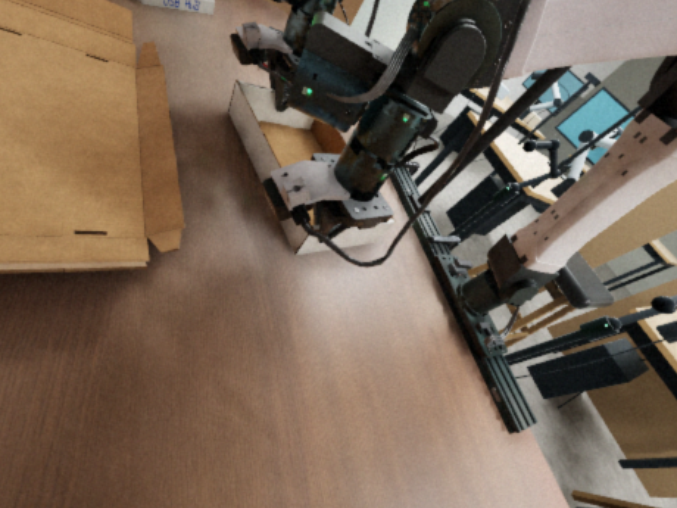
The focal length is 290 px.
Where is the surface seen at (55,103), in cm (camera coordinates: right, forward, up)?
(-33.7, 35.1, 17.8)

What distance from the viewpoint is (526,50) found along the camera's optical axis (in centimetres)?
20.8

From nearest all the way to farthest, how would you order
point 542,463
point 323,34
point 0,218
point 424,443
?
point 323,34 → point 0,218 → point 424,443 → point 542,463

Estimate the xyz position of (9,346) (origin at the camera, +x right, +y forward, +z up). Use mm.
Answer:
(-250, 218, -71)

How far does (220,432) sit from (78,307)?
0.166 metres

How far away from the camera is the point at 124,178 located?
0.341 meters

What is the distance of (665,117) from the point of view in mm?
285

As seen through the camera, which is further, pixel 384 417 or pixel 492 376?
pixel 492 376

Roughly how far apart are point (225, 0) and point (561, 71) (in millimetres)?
817

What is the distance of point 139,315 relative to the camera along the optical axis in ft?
0.893

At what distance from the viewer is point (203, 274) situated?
1.074 ft

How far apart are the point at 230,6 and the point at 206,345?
895 millimetres

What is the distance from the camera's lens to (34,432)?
0.657ft

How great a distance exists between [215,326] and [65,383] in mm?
118

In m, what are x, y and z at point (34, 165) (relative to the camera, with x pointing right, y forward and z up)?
(-0.310, 0.299, 0.090)

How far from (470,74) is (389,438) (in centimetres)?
36.4

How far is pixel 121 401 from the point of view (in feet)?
0.761

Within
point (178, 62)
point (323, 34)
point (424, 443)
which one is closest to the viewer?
point (323, 34)

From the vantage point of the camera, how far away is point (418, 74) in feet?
0.702

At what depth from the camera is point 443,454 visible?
352 mm

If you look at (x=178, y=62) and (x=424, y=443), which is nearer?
(x=424, y=443)

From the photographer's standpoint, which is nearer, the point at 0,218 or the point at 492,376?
the point at 0,218

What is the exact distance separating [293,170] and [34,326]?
256 mm
